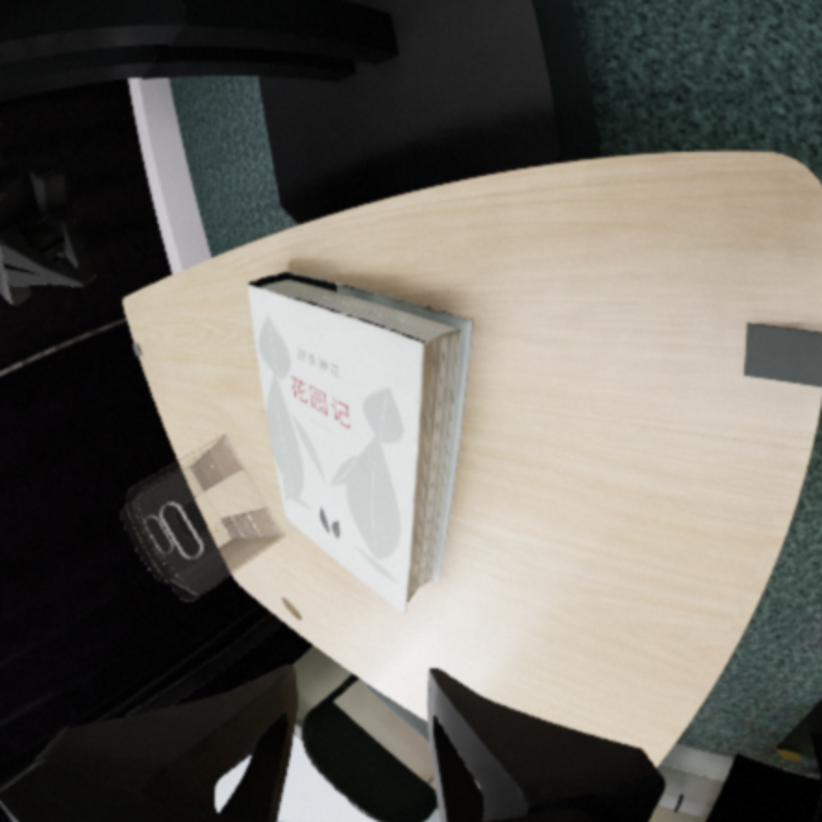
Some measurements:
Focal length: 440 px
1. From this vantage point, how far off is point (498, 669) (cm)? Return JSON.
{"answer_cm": 32.5}
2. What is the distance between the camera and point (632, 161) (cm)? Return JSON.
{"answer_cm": 12.6}
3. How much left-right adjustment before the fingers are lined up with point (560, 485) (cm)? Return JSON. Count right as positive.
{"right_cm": 9.9}
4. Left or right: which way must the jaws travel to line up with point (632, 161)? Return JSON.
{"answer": "right"}
